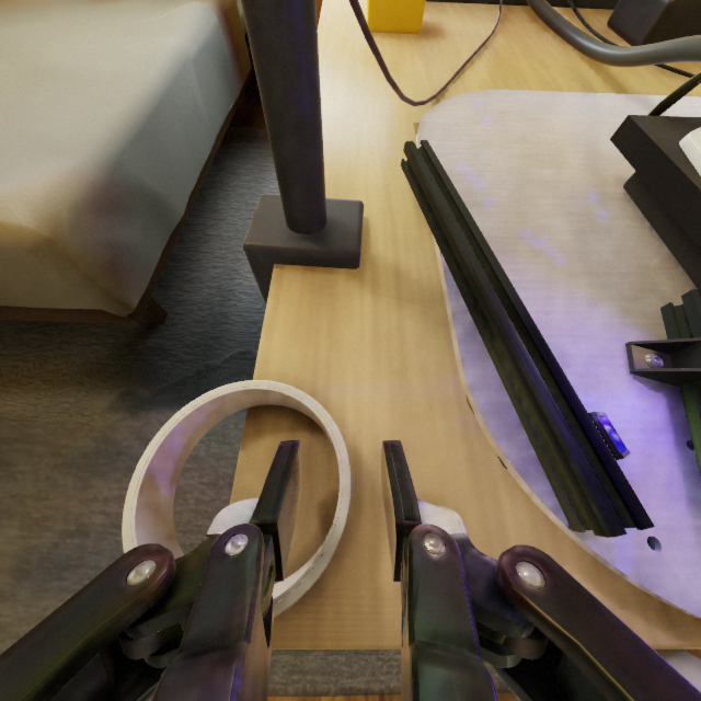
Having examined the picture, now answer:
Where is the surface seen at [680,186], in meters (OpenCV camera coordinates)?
(0.212, -0.105, 0.174)

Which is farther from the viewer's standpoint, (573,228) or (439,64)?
(439,64)

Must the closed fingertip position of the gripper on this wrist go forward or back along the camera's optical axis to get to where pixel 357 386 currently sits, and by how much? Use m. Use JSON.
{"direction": "forward", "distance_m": 0.041}

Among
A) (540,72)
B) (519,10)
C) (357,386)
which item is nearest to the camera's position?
(357,386)

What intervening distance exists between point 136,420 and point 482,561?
1.099 m

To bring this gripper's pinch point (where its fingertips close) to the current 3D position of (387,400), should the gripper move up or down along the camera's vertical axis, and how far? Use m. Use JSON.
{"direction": "up", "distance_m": 0.018}

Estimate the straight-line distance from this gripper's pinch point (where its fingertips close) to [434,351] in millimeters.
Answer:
87

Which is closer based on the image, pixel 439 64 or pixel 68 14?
pixel 439 64

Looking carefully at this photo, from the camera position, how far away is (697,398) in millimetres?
138

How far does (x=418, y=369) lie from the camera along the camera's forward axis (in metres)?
0.156

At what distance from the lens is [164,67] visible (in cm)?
86.8

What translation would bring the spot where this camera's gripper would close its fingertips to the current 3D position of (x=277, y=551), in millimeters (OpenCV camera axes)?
(-16, 9, -36)

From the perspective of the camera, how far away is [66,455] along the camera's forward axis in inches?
32.33

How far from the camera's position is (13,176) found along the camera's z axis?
572 millimetres

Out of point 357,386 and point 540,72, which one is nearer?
point 357,386

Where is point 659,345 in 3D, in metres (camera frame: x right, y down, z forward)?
(0.172, -0.003, 0.150)

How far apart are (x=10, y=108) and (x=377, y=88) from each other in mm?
1025

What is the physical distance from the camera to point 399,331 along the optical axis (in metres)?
0.167

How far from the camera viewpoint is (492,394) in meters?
0.143

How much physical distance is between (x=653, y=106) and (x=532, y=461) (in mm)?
446

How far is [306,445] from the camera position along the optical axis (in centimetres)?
13.6

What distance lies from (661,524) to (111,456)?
3.742ft

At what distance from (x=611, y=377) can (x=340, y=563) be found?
0.170 m

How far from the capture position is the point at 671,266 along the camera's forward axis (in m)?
0.190

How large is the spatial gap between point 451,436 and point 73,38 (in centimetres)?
167.0

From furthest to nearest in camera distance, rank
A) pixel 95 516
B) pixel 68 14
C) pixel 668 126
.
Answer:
1. pixel 68 14
2. pixel 95 516
3. pixel 668 126

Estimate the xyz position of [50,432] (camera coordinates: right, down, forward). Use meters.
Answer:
(-0.940, 0.256, 0.850)
